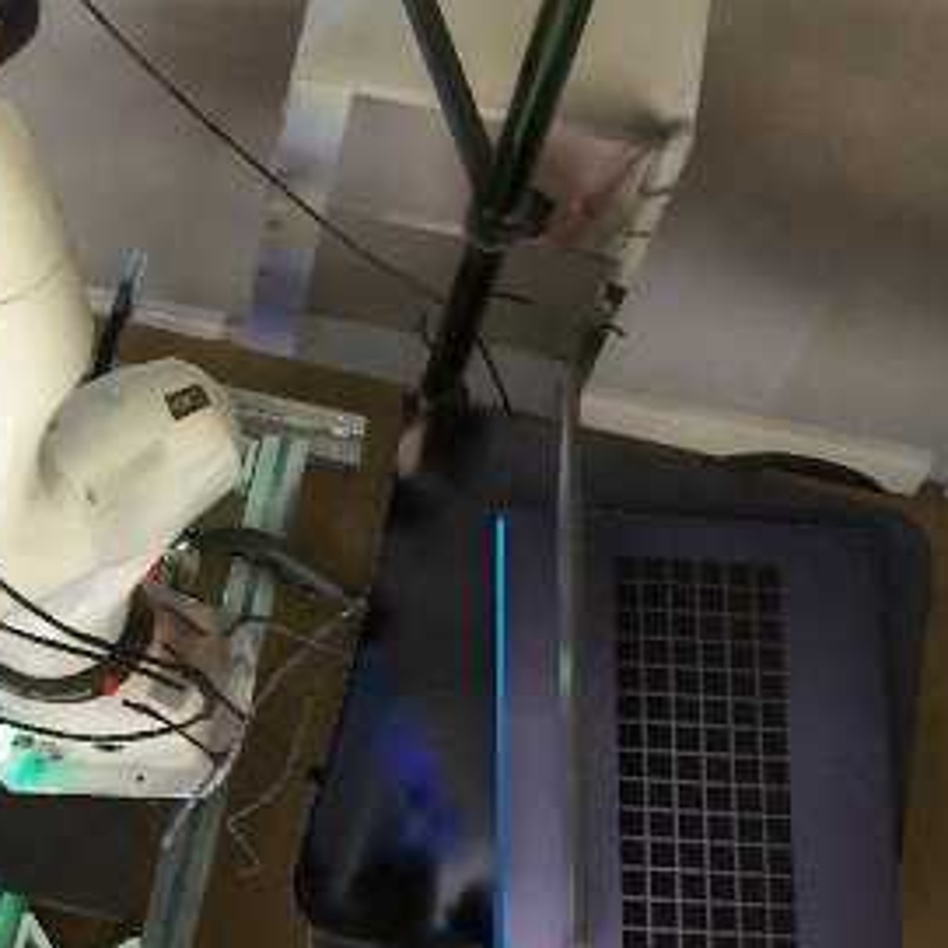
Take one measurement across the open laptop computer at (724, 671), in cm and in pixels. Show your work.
Actual span ≈ 27.0 cm
Endpoints: (496, 671), (885, 671)
Span in pixels = 885 - 496 = 389 px
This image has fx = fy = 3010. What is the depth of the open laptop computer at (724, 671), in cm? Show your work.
Distance = focal length × actual span / span in pixels = 3010 × 27.0 / 389 = 208.9 cm
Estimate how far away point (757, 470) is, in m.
2.394
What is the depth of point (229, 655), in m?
2.219
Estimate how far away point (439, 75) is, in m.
2.128
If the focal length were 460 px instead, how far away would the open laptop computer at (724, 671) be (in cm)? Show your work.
Distance = focal length × actual span / span in pixels = 460 × 27.0 / 389 = 31.9 cm
